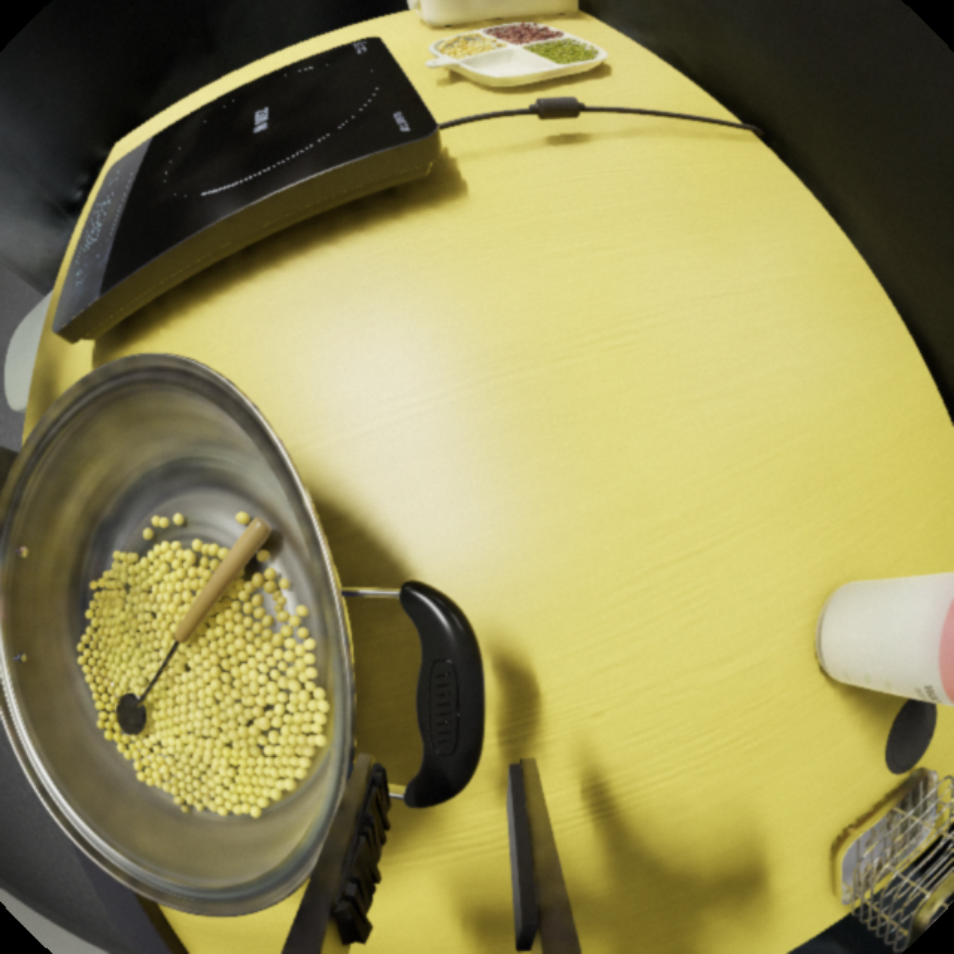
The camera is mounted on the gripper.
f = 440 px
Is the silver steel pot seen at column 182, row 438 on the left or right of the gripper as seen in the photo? left
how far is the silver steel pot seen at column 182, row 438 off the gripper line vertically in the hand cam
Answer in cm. up: 8.2
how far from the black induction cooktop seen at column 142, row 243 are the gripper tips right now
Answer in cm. 38.8
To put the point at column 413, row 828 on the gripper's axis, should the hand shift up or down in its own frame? down
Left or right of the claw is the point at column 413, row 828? left
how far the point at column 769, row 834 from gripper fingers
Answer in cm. 23.2
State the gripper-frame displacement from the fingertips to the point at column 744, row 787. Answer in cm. right: 15.7, down: 10.2, forward: 5.5
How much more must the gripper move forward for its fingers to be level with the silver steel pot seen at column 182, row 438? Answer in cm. 14.0
